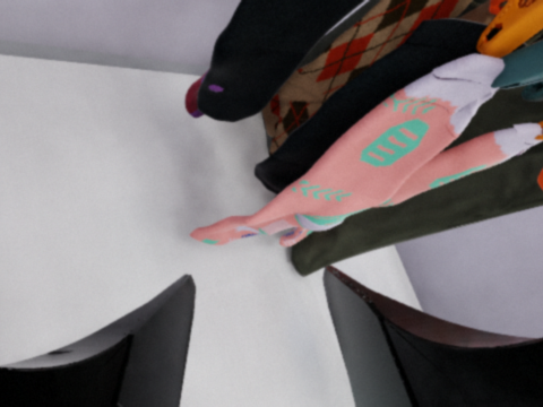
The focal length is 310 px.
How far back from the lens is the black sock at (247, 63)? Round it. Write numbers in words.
Twenty-seven centimetres.

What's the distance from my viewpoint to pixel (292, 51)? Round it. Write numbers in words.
Twenty-seven centimetres.

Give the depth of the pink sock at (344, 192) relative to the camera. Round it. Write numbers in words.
Twenty-nine centimetres.

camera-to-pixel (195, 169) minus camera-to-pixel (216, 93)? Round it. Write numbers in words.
Twenty centimetres.

